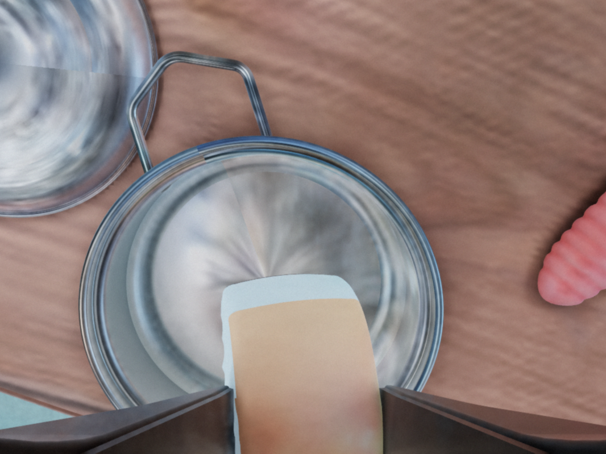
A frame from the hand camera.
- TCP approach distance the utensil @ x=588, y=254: 7 centimetres
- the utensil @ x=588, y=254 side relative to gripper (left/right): right
